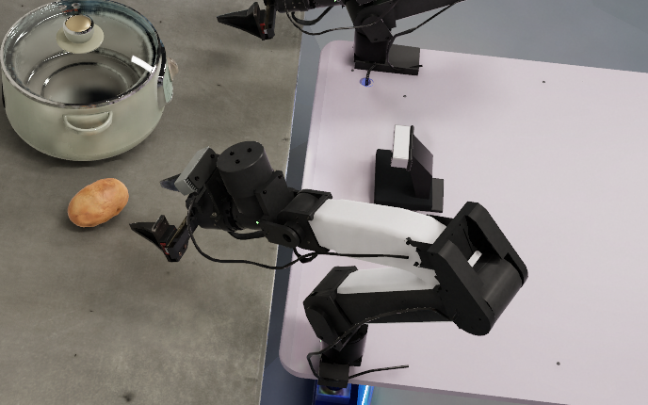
The distance from the pale green pot @ (40,121) to the orange brown potato @ (94,197) is 15 cm.
The estimated depth of the clear glass lid @ (78,64) from the camera is 161 cm.
Seen from the camera, of the orange brown potato @ (94,197) and pixel (364,59) the further one is pixel (364,59).
